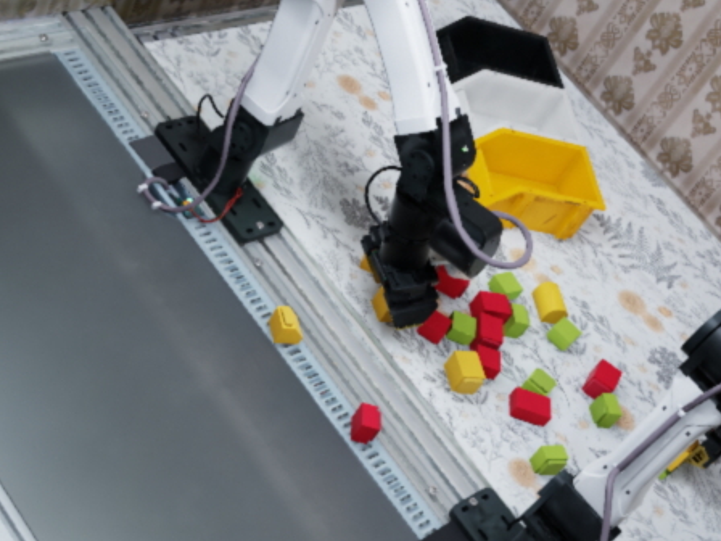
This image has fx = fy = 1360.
If you measured straight from the yellow-orange toy block at <551, 301> to the black container at <531, 58> with a ruler, what would you get? Tell me briefly. Answer: About 0.50 meters apart.
Compare the depth of the small red toy brick at <364, 430> and the white container at <502, 107>; which is closer to the camera? Answer in a sentence. Answer: The small red toy brick sits closer.
Tell me the distance from the viewpoint to the green toy brick at <546, 385>. Tell me briefly. Answer: 1.67 meters from the camera.
So how far away from us is the yellow-orange toy block at <551, 301> in this picture? Tell me briefly. Answer: 1.78 meters or so.
Find the depth of the spot at pixel <630, 327>. Tell me briefly. Answer: About 1.85 meters from the camera.
